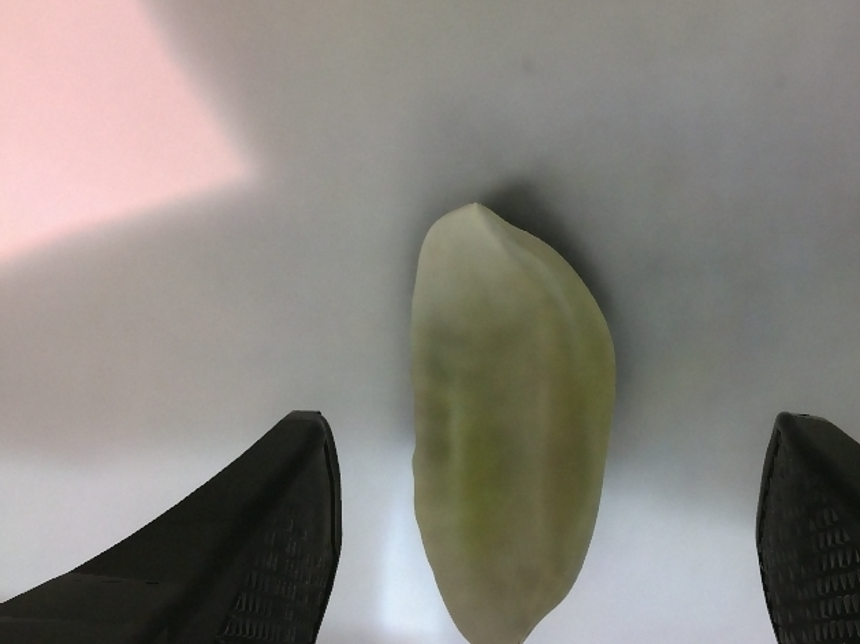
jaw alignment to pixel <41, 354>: Left by 3 inches, up by 0 inches.
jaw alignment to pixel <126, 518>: Left by 3 inches, down by 1 inch.
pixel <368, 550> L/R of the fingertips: Left.
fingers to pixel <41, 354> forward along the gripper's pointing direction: 1 inch.
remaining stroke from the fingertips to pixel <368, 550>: 1 inch.
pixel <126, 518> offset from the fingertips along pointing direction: 1 inch.
